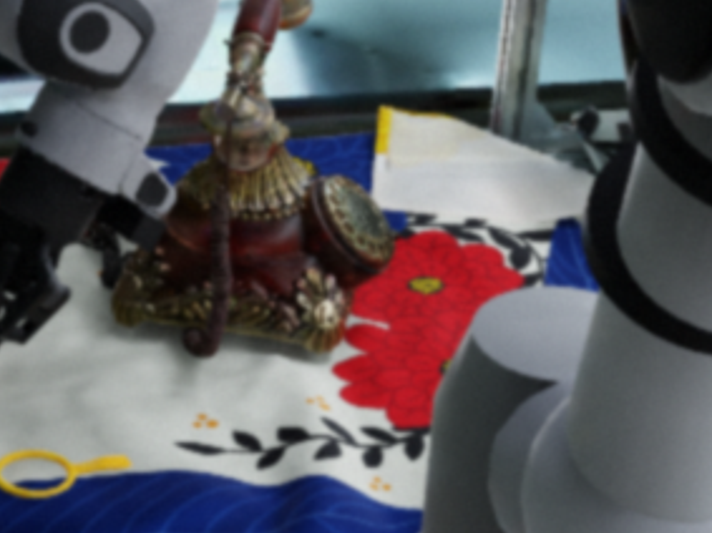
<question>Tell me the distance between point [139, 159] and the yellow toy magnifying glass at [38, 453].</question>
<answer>0.8 feet</answer>
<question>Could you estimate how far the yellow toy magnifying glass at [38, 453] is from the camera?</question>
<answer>8.1 feet</answer>
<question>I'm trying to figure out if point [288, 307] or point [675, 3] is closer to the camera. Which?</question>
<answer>Point [675, 3]</answer>
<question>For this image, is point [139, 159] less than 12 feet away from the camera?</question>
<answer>Yes</answer>
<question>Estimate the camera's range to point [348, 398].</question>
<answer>8.4 feet</answer>
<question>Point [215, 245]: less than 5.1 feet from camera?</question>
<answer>No</answer>
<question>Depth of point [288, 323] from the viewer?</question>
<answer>8.5 feet</answer>
